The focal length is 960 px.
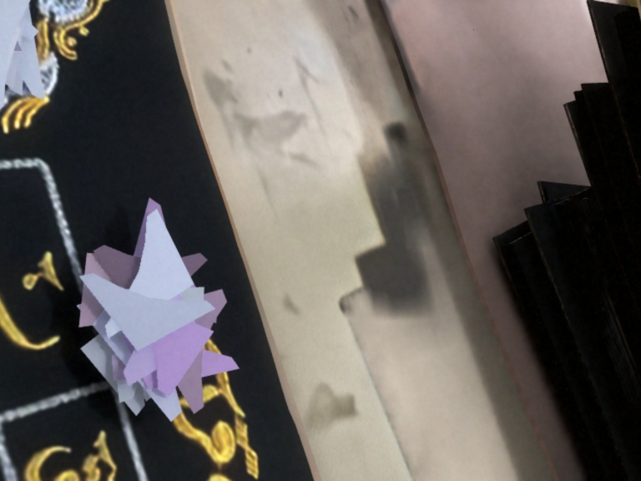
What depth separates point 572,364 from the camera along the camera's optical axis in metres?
0.583

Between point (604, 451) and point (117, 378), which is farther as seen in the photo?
point (604, 451)

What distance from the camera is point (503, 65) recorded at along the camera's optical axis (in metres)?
0.682

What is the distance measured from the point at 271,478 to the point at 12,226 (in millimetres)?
134

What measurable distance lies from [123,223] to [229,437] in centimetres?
8.8

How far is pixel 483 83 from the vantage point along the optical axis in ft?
2.124

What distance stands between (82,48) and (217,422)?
147 mm

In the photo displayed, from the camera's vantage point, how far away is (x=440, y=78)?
594mm

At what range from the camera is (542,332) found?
575 mm

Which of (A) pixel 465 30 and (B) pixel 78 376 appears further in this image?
(A) pixel 465 30

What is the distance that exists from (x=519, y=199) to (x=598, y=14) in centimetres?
13.3

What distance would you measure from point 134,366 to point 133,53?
130 mm

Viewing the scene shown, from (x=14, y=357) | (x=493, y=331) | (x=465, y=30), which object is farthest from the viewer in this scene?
(x=465, y=30)

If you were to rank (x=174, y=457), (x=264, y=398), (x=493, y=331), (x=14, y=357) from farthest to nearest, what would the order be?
(x=493, y=331) > (x=264, y=398) > (x=174, y=457) > (x=14, y=357)

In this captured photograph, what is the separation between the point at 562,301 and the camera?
0.578 m

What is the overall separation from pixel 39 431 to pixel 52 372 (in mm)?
20

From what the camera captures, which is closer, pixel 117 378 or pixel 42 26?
pixel 117 378

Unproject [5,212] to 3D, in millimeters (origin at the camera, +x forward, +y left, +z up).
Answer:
(313, 103, 9)

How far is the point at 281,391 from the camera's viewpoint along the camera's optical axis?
38.0cm

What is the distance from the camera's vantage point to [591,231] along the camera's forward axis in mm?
579

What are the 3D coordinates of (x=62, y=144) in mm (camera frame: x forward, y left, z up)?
(339, 91, 34)

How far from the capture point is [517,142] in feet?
2.160

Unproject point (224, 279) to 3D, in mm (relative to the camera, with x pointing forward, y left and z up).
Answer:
(377, 38, -15)
